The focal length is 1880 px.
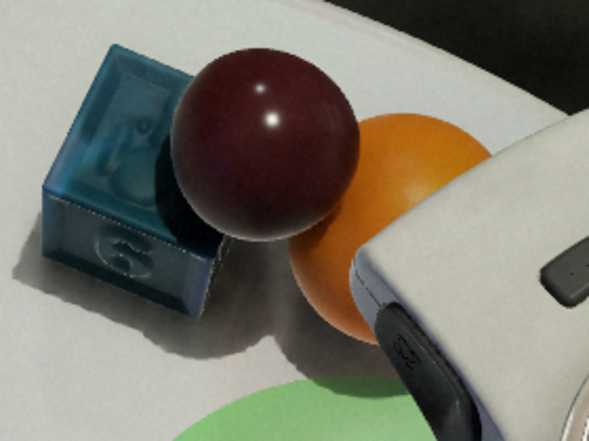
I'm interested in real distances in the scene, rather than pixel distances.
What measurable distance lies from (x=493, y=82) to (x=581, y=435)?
1.170ft

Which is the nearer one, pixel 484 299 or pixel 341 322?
pixel 484 299

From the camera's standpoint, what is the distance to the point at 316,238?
1.815 feet

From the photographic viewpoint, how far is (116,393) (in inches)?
22.91

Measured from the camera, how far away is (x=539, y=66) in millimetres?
1884

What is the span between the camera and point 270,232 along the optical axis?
52.7 cm

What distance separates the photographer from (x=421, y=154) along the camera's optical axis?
548 millimetres

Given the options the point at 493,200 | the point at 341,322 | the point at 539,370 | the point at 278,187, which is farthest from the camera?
the point at 341,322

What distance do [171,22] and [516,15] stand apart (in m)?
1.303

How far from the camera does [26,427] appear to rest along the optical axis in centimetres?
57.3

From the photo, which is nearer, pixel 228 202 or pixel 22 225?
pixel 228 202

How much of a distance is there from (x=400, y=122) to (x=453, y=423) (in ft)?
0.792

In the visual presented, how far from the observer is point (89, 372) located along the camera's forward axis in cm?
58.3

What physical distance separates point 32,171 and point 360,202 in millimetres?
122

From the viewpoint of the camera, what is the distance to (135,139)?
55.8cm

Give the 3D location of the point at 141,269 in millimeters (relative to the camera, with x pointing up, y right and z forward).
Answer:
(-15, -47, 574)

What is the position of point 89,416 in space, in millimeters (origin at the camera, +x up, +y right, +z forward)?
(-61, -63, 578)

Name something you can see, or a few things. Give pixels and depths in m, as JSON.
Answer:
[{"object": "dark red toy plum", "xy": [236, 145], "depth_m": 0.512}]
